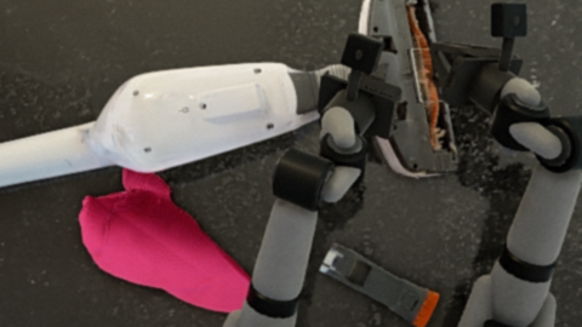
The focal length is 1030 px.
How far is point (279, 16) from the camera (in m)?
1.513
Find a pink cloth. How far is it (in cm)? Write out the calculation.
Location: (137, 216)
Edge pixels: (106, 196), (207, 308)
Apparent size = sqrt((207 - 106)^2 + (308 - 196)^2) = 151 px
True size ≈ 21.4 cm
Depth = focal length * true size / apparent size = 1030 * 21.4 / 151 = 146.0 cm
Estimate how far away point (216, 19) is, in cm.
152.7
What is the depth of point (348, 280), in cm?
141.5
